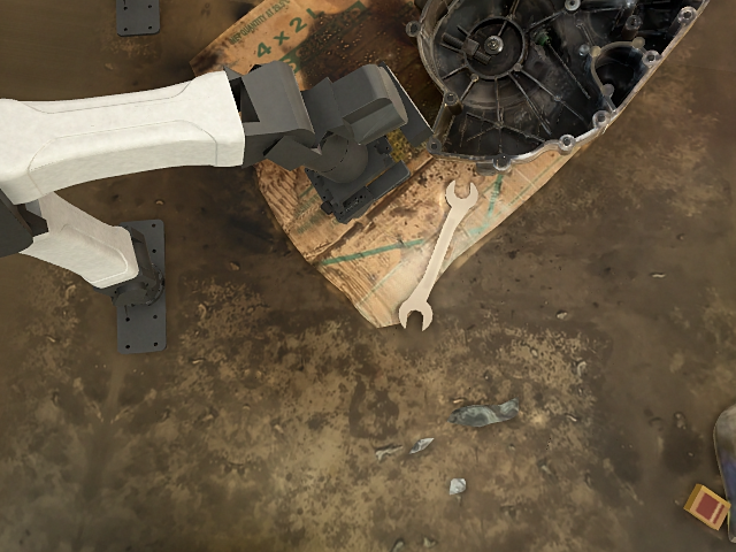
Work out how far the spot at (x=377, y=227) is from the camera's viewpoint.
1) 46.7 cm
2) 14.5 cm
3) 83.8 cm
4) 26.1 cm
3
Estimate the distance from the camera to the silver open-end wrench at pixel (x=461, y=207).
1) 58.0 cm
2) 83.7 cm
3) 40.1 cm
2
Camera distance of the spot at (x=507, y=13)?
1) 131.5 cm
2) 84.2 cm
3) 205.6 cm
2
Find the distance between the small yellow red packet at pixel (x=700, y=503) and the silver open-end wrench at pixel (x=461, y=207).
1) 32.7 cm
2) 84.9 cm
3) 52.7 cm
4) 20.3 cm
3
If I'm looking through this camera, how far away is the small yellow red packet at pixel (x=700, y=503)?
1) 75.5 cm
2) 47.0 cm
1
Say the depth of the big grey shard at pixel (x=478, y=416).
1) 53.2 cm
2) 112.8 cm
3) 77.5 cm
3
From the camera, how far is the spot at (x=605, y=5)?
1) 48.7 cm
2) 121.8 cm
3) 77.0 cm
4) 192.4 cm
3
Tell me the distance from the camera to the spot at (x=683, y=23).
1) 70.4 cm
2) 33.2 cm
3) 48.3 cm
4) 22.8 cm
1
